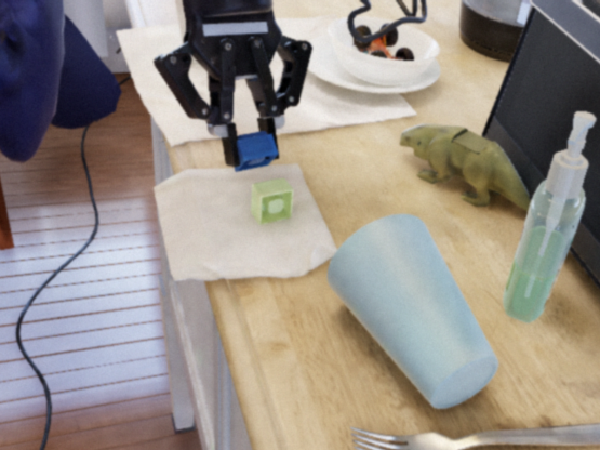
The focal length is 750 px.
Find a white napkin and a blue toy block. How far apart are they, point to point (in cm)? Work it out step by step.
White napkin: pixel (188, 217), depth ~ 65.5 cm
Blue toy block: pixel (251, 156), depth ~ 64.7 cm
Difference in the image plane ~ 7.7 cm
Depth difference = 65.5 - 64.7 = 0.8 cm
Total distance = sqrt(difference in the image plane**2 + depth difference**2) = sqrt(7.7**2 + 0.8**2) = 7.7 cm
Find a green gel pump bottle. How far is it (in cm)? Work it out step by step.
Location: (537, 279)
Edges: (529, 207), (578, 225)
Size in pixels = sqrt((578 - 529)**2 + (225 - 207)**2) = 52 px
Actual size ~ 4.1 cm
Distance from the camera = focal length * actual size / size in pixels = 750 * 4.1 / 52 = 59.1 cm
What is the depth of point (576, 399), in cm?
56.1
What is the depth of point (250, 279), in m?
0.609
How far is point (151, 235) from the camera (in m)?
2.030
